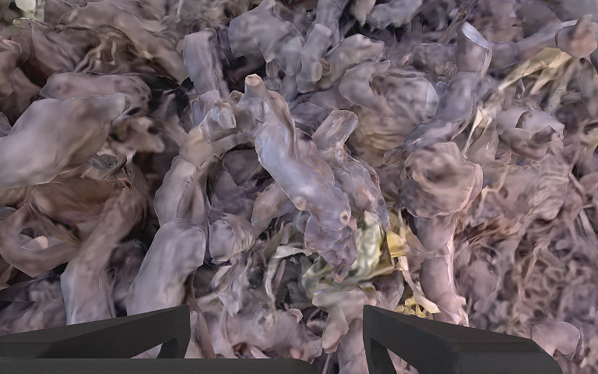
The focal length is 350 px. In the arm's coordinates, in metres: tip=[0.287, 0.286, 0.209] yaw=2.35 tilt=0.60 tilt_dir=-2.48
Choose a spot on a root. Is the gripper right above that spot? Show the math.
Root: at (41, 135)
Where the gripper would land: (271, 341)
Offset right in the image ≈ -0.139 m
Offset up in the image ≈ 0.103 m
Image right, in the arm's axes = (cos(yaw), sin(yaw)) = (cos(2.35), sin(2.35)) = (-0.703, 0.711)
Image up, in the arm's axes = (-sin(yaw), cos(yaw)) = (-0.711, -0.703)
Move = offset right × image right + offset up × image up = -0.139 × (-0.703, 0.711) + 0.103 × (-0.711, -0.703) = (0.024, -0.171) m
New position = tip + move = (0.287, 0.286) + (0.024, -0.171) = (0.311, 0.115) m
Distance to move = √(0.024² + (-0.171)²) = 0.173 m
Lined up (within 0.02 m)? 0.173 ≥ 0.02, so no
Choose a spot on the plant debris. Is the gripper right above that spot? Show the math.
Plant debris: at (157, 51)
Where the gripper would land: (271, 341)
Offset right in the image ≈ -0.145 m
Offset up in the image ≈ 0.312 m
Image right, in the arm's axes = (cos(yaw), sin(yaw)) = (cos(2.35), sin(2.35)) = (-0.703, 0.711)
Image up, in the arm's axes = (-sin(yaw), cos(yaw)) = (-0.711, -0.703)
Move = offset right × image right + offset up × image up = -0.145 × (-0.703, 0.711) + 0.312 × (-0.711, -0.703) = (-0.120, -0.322) m
New position = tip + move = (0.287, 0.286) + (-0.120, -0.322) = (0.167, -0.036) m
Distance to move = √((-0.120)² + (-0.322)²) = 0.344 m
Lined up (within 0.02 m)? 0.344 ≥ 0.02, so no
